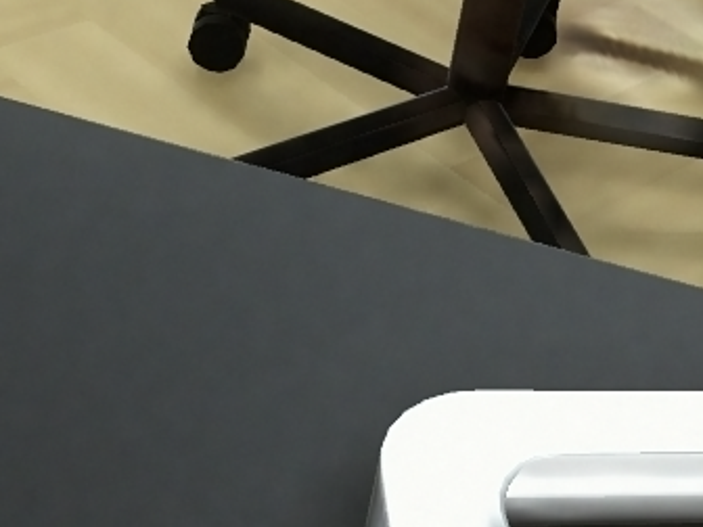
Q: Of the two, the spot at (x=536, y=170) and the spot at (x=423, y=308), which is closest to the camera?
A: the spot at (x=423, y=308)
Q: Give me the direct distance from the spot at (x=132, y=350) to the spot at (x=536, y=170). Roughly is fine. Don't use digits.
A: one hundred twenty-three centimetres
Q: Between the spot at (x=220, y=279) and the spot at (x=53, y=486), how far is it? Roughly is fine. Don't use digits.
A: five centimetres
